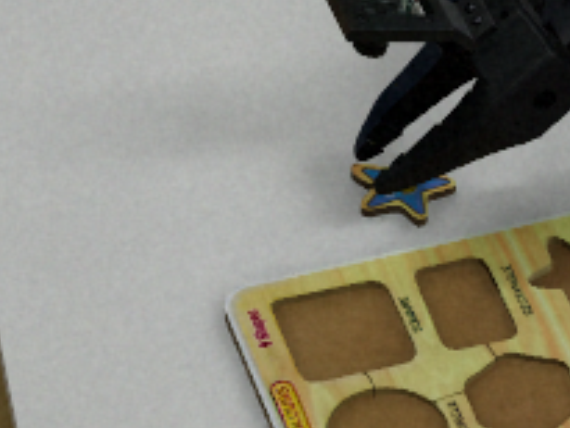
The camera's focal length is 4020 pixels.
is the camera less than 3 feet away from pixel 312,23 No.
What's the distance to pixel 226,232 from the camera position (feet)? Round it. ~5 feet.
How far does pixel 37,107 lie from the point of view of this shot (feet)? Round it. ~6 feet.
Could you estimate how far pixel 184,162 is from the camera (feet)? Round it. ~6 feet.
depth of pixel 351,62
In feet, please. Round it. ~6 feet.
